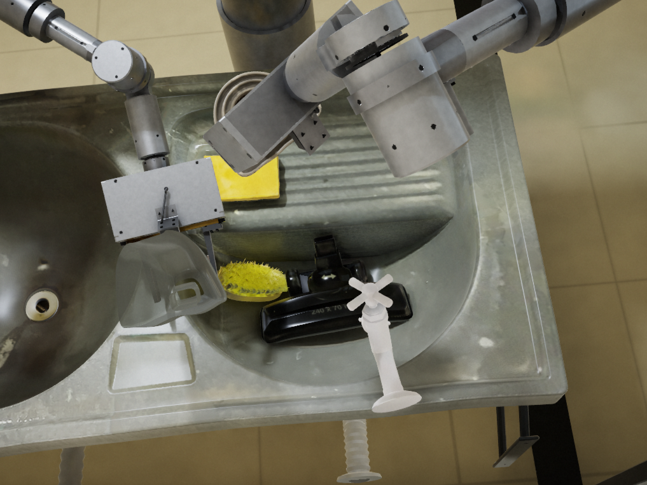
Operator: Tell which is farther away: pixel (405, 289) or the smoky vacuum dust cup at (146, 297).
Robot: pixel (405, 289)
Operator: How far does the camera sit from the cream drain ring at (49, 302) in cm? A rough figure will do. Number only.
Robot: 134
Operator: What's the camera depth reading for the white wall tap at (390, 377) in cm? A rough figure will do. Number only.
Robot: 83
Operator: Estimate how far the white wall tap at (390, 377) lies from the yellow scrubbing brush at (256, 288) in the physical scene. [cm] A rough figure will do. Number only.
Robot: 45
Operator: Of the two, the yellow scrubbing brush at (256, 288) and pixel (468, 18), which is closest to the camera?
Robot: pixel (468, 18)
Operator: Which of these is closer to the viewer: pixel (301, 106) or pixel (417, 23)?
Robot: pixel (301, 106)
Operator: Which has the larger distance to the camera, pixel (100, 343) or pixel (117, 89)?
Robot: pixel (100, 343)
